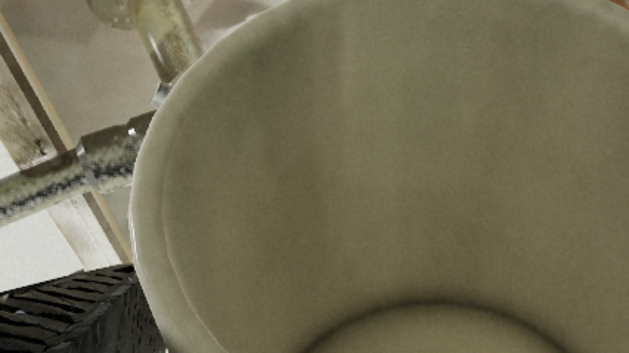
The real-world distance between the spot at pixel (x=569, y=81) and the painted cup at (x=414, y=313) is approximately 2.7 inches.
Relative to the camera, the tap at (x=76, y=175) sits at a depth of 14.0 inches.
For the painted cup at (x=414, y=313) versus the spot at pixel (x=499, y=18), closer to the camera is the spot at pixel (x=499, y=18).
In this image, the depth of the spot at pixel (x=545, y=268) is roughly 7.3 inches.
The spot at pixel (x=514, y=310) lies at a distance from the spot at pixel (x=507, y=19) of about 2.8 inches.
